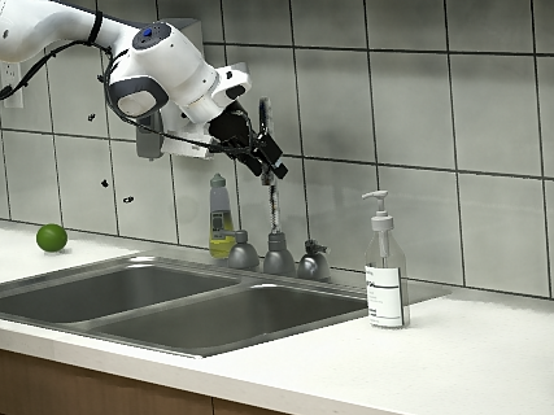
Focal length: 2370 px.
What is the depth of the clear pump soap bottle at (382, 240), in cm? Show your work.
Real size ≈ 22.1 cm
Edge pixels: (379, 190), (390, 329)
Size in pixels = sqrt((390 - 379)^2 + (329 - 190)^2) = 139 px
Depth = focal length * real size / size in pixels = 2370 * 22.1 / 139 = 376.8 cm
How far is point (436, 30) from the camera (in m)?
3.985
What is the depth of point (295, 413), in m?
3.450
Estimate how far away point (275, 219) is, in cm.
428.8
